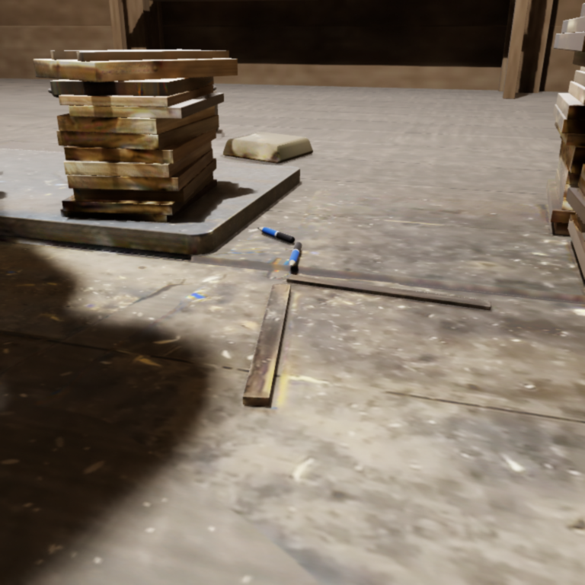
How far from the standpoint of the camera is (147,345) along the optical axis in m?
0.417

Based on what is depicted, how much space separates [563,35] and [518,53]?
177.3cm

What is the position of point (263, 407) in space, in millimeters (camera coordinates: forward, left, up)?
(347, 17, -67)

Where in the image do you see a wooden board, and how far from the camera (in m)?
[178, 86], 0.587 m

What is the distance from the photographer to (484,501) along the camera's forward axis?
277 mm

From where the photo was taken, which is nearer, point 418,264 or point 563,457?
point 563,457

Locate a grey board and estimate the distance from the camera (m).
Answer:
(215, 221), 0.607 m

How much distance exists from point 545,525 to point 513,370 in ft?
0.453

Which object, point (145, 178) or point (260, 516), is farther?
point (145, 178)

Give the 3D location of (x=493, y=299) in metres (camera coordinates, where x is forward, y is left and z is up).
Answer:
(0.493, -0.166, -0.006)

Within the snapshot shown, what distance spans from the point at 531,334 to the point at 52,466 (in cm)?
32.8

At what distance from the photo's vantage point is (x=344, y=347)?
0.415 metres

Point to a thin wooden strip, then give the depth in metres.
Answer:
(260, 370), 0.373 metres

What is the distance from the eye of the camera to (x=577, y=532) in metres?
0.260

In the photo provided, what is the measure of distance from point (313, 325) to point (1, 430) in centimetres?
21.8

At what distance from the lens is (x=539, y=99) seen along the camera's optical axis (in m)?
2.120

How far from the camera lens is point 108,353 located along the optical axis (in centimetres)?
40.6

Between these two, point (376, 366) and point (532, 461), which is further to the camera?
point (376, 366)

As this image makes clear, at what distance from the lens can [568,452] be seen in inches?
12.25

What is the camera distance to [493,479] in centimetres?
29.1
